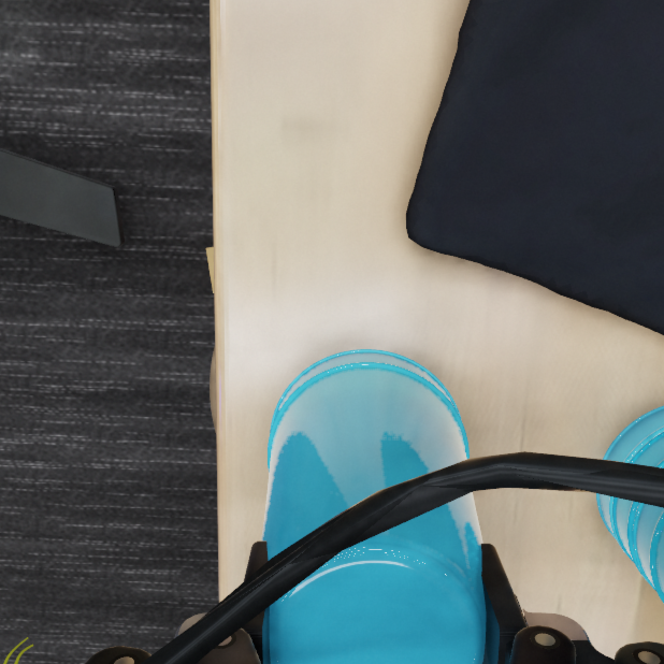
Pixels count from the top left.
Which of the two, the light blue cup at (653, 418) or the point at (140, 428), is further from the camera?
the point at (140, 428)
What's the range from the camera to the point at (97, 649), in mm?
1516 mm
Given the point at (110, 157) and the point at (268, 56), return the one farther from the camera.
the point at (110, 157)
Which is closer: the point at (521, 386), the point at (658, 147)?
the point at (658, 147)
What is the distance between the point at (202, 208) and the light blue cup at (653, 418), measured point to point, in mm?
1069 mm
